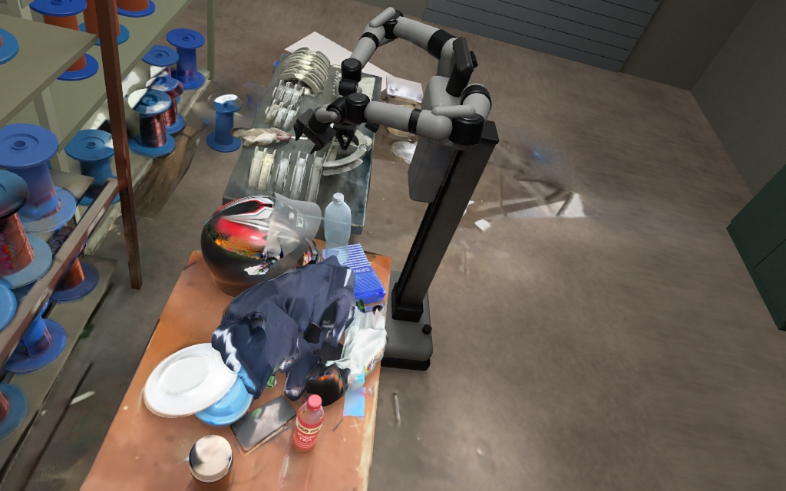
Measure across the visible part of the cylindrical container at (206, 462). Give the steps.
True size ≈ 9.4 cm
Edges: (188, 462), (233, 462)
Apparent size = 233 - 188 = 45 px
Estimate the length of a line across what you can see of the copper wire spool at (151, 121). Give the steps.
True size ≈ 36.1 cm
Edges: (149, 89), (155, 157)
Apparent size = √((155 - 149)² + (157 - 89)²) = 68 px
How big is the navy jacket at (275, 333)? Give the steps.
True size ≈ 45.0 cm
Edges: (242, 381), (332, 255)
Apparent size = √((332 - 242)² + (381 - 255)²) = 155 px
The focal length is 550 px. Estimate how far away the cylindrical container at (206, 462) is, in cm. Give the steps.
Distance = focal length · true size / apparent size = 550 · 9.4 / 45 = 114.9 cm
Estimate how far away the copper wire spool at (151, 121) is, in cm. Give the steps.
Distance = focal length · true size / apparent size = 550 · 36.1 / 68 = 292.0 cm
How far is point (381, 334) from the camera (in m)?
1.62
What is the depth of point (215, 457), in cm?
115.6
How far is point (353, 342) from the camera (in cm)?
155.8
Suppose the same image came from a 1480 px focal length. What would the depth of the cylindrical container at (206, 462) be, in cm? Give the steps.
Distance = focal length · true size / apparent size = 1480 · 9.4 / 45 = 309.2 cm
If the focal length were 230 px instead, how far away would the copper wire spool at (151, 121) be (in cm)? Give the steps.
Distance = focal length · true size / apparent size = 230 · 36.1 / 68 = 122.1 cm
